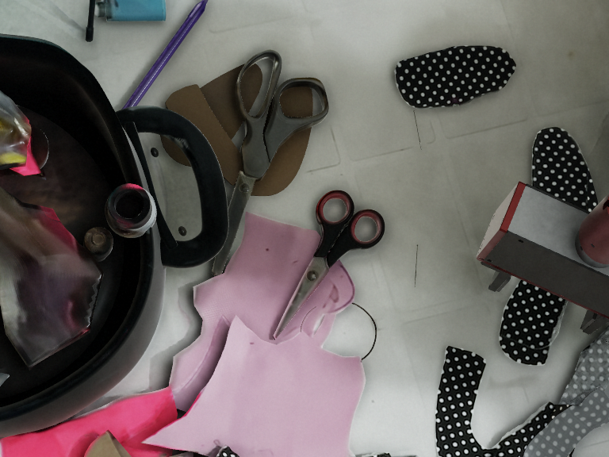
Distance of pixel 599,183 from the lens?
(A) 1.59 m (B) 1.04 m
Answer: A
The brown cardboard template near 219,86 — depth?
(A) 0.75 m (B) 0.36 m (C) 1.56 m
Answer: C
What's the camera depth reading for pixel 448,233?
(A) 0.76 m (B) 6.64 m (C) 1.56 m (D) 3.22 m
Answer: C
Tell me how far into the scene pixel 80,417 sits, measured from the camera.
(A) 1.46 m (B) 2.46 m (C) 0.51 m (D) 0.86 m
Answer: A
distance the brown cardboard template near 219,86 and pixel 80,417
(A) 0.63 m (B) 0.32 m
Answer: B
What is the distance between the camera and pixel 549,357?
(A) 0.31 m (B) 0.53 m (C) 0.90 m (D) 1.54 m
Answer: D
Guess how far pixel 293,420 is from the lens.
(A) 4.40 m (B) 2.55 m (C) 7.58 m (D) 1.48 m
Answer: D
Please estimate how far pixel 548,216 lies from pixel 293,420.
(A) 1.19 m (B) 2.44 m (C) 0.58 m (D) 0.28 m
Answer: D
